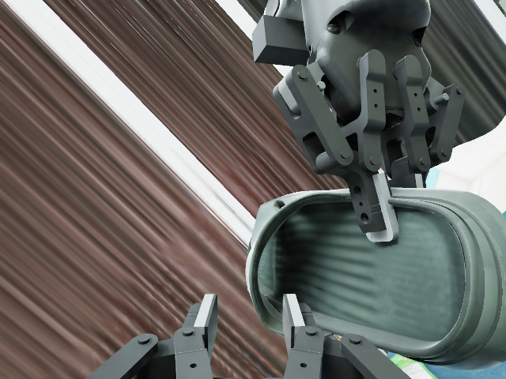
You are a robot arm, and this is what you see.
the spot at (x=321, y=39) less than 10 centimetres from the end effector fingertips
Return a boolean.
False
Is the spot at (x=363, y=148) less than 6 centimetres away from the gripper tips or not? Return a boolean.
False
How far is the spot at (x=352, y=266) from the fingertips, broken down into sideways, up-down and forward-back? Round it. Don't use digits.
Seven centimetres right, one centimetre up and four centimetres forward
